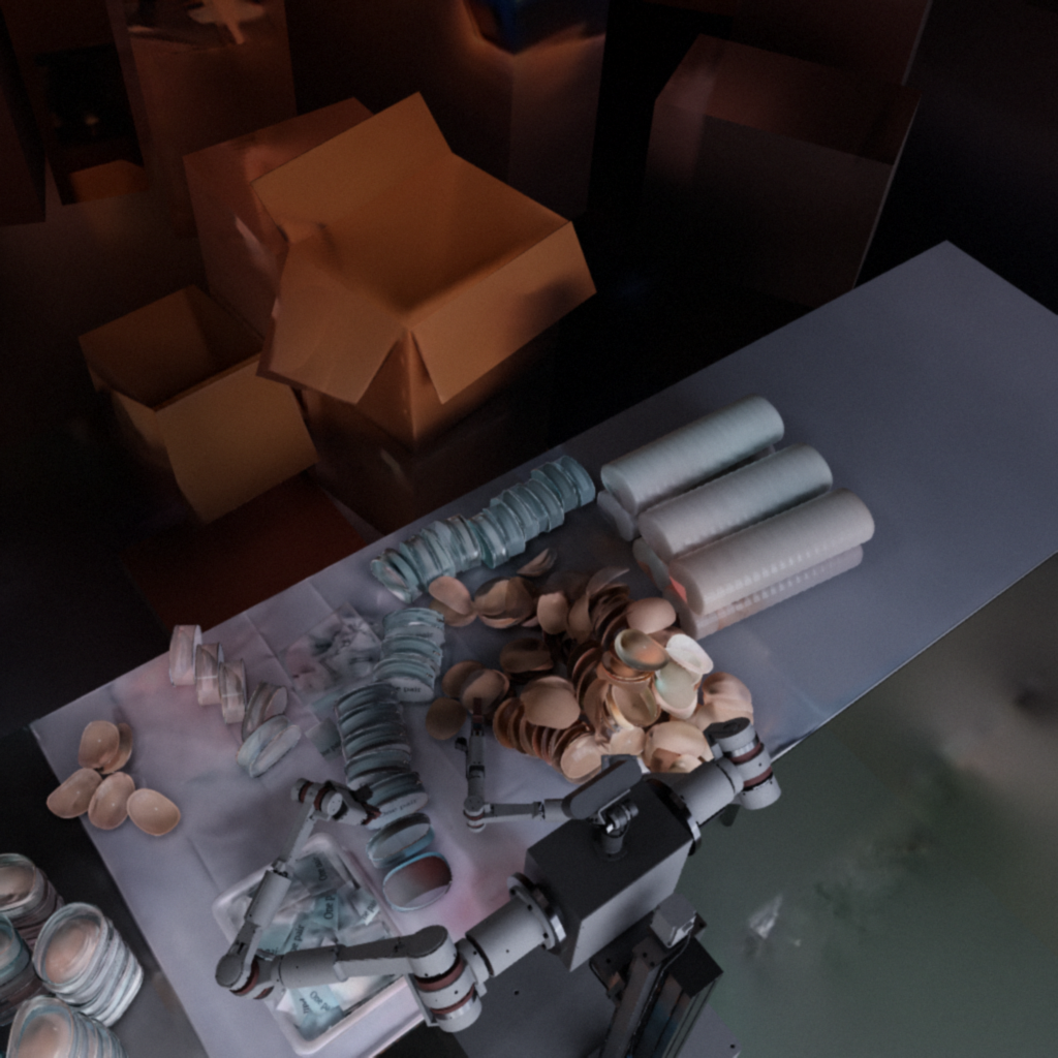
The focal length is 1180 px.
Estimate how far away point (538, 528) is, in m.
3.325
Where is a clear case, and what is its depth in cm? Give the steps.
Location: (429, 867)
Edges: (386, 899), (450, 867)
Span in pixels = √((450 − 386)² + (899 − 867)²) = 72 px
Physical span ≈ 16.7 cm
Distance from the camera = focal length × physical span ÷ span in pixels = 1180 × 16.7 ÷ 72 = 273.7 cm
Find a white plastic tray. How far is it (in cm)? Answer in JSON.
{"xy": [288, 1027], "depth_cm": 240.6}
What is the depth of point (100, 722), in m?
2.894
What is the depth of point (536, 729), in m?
2.935
